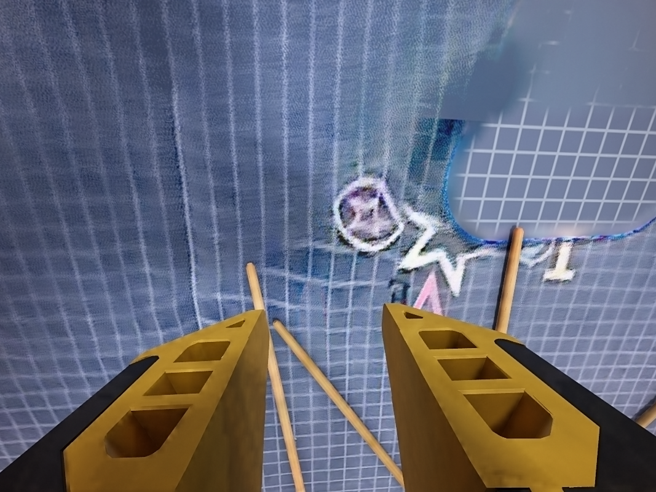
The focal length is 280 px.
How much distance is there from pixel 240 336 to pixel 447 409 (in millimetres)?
50

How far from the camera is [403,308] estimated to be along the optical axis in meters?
0.09

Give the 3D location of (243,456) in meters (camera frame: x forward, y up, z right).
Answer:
(0.059, -0.048, -0.019)

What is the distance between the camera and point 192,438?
0.132ft

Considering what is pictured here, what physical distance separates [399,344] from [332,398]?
0.472ft

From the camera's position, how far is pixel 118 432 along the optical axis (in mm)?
44

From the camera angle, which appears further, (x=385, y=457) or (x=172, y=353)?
(x=385, y=457)

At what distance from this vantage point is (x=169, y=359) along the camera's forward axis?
2.44 inches

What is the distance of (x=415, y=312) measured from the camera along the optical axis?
0.08 m

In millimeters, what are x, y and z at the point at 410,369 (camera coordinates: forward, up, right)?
(63, -29, 18)

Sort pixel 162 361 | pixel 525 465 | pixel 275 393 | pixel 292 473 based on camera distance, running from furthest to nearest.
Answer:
pixel 292 473 → pixel 275 393 → pixel 162 361 → pixel 525 465

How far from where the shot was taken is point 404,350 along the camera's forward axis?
0.222 feet

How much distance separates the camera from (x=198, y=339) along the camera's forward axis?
7.1 centimetres

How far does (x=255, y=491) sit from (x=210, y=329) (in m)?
0.04

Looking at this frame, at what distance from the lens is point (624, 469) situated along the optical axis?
34 mm

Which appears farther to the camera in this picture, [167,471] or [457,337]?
[457,337]

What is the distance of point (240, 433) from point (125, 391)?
0.081 ft
